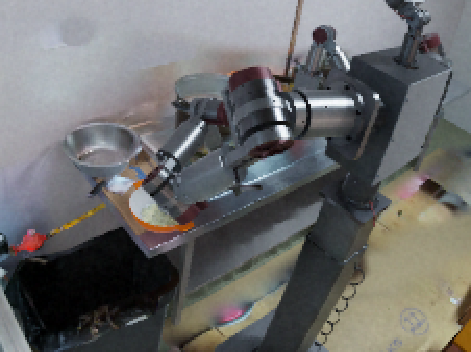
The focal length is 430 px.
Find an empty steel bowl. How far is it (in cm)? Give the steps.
Pixel: (90, 146)
Opposite edges: (65, 151), (139, 151)
Size in pixels = 139 − 65 = 74 px
Actual size ≈ 25.9 cm
Depth = focal length × actual size / size in pixels = 430 × 25.9 / 74 = 150.5 cm
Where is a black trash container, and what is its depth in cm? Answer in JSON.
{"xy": [51, 300], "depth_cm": 151.2}
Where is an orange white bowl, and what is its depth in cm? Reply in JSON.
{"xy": [138, 200], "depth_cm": 133.0}
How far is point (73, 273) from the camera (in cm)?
151.3
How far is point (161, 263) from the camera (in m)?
1.484
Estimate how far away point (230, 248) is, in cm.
201.1
